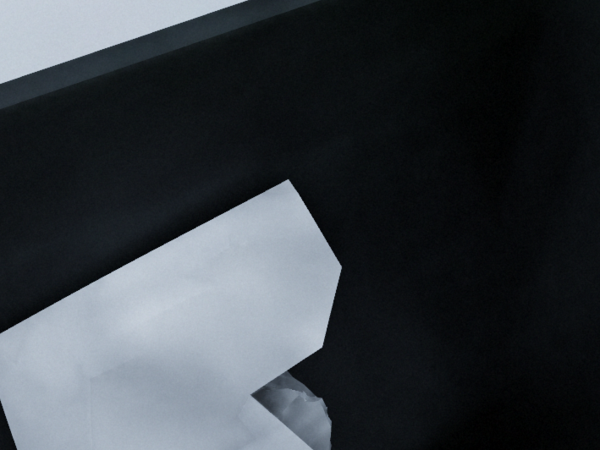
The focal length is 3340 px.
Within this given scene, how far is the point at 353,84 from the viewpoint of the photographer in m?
0.566

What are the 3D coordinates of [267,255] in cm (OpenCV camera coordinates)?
(-0.5, 0.5, 56.8)

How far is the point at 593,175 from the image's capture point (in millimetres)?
606

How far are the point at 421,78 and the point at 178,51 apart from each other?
52 mm

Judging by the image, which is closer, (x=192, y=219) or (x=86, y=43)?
(x=192, y=219)

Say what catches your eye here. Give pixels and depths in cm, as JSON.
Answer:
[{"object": "white paper scrap", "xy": [143, 389], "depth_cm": 56.7}]

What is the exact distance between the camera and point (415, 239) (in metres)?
0.605

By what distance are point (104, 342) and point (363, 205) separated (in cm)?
5.6

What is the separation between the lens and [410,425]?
2.121 ft

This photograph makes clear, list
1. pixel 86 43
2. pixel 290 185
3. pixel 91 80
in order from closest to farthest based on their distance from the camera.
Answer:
pixel 91 80
pixel 290 185
pixel 86 43

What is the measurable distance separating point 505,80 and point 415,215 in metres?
0.032

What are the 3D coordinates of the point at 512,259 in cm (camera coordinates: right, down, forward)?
(4.0, 0.6, 62.3)

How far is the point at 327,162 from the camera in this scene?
57.8cm

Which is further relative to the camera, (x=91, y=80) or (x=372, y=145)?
(x=372, y=145)

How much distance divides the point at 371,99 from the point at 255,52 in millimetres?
30

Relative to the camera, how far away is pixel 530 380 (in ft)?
2.134

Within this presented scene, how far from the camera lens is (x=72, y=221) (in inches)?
21.98

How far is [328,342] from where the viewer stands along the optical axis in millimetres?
616
